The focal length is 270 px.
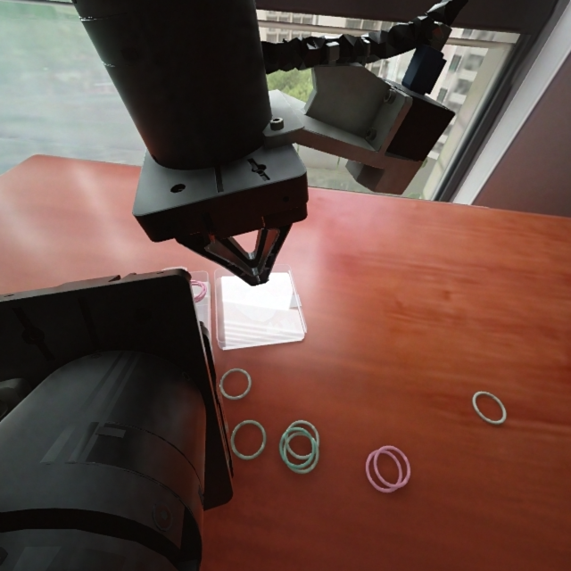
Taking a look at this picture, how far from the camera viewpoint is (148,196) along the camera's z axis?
0.101 meters

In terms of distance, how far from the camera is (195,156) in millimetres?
104

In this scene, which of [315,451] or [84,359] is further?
[315,451]

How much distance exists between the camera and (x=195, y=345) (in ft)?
0.318

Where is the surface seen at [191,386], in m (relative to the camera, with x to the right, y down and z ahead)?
(-0.033, 0.035, 0.095)

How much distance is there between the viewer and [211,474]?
111mm

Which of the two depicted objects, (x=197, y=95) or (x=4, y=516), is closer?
(x=4, y=516)

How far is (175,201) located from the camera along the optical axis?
0.096 metres

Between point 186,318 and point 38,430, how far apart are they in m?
0.045

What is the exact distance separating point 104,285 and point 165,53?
0.072 metres

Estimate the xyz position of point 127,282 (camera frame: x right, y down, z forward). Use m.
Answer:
(-0.050, -0.001, 0.087)

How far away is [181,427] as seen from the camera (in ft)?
0.243

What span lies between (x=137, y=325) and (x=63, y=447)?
0.042m

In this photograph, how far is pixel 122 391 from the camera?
0.235ft

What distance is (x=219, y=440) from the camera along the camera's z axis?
108 millimetres

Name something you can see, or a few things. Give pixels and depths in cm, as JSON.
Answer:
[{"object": "pink rubber band", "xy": [395, 449], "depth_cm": 15.9}]

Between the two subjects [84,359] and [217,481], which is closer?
[84,359]
